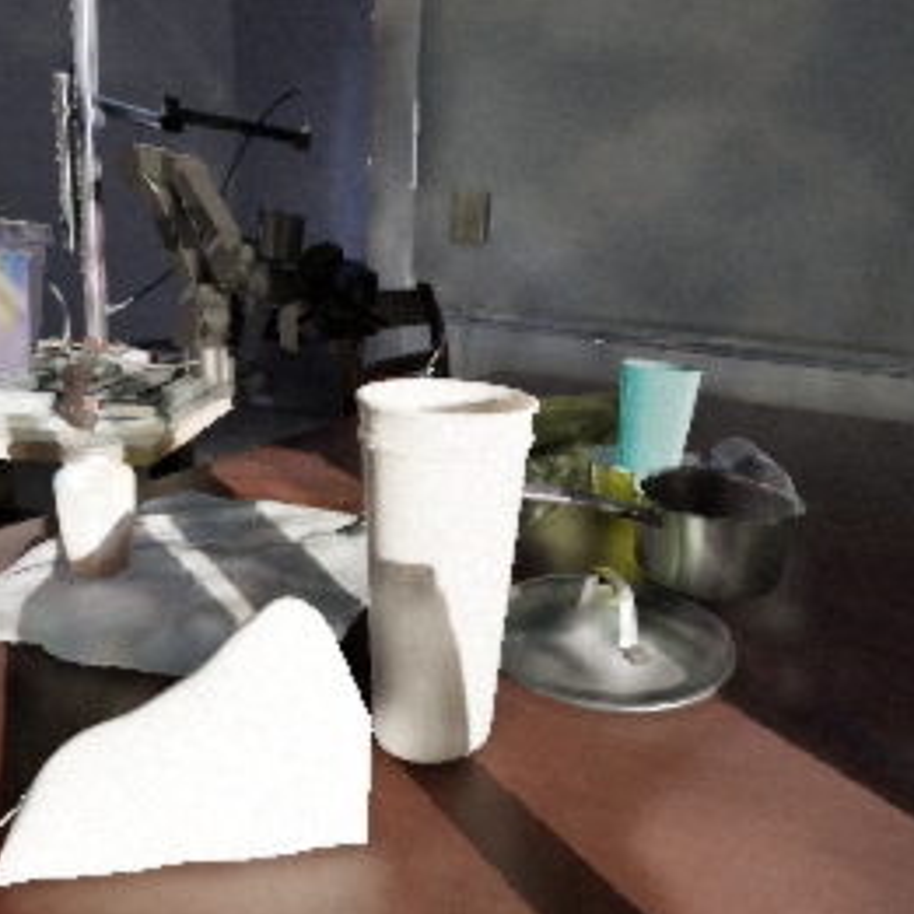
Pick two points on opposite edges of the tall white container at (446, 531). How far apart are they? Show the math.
Actual size ≈ 20.8 cm
Opposite edges: (446, 381), (446, 759)
Size in pixels = 759 - 381 = 378 px
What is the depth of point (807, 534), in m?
0.803
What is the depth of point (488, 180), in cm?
171.6
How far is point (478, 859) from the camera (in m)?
0.333
